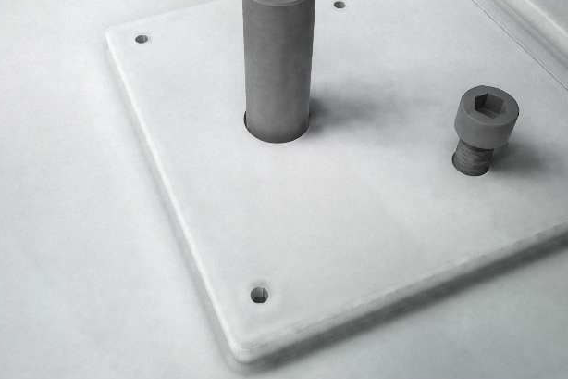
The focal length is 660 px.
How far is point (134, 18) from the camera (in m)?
0.21
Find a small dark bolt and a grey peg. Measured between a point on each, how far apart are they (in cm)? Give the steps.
Small dark bolt: pixel (484, 129), depth ~ 14.5 cm
Grey peg: pixel (277, 19), depth ~ 13.8 cm
Offset in the image plane ~ 5.1 cm
Depth offset = 14.5 - 13.8 = 0.7 cm
Total distance = sqrt(offset in the image plane**2 + depth offset**2) = sqrt(5.1**2 + 0.7**2) = 5.1 cm
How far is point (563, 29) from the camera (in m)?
0.20
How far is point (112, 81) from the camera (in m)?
0.19
